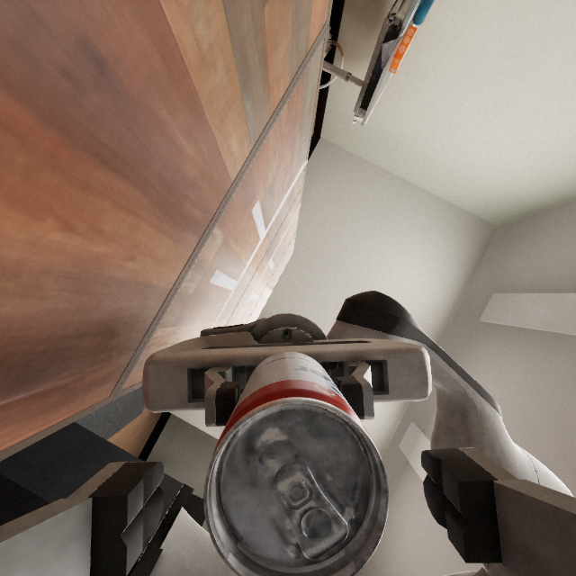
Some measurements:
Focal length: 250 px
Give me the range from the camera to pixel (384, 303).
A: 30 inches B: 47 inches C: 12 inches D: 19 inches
C
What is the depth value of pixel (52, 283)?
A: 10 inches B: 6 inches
B
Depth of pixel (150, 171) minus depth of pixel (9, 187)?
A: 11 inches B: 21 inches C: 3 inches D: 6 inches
C
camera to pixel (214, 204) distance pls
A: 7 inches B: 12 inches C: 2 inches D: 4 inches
B
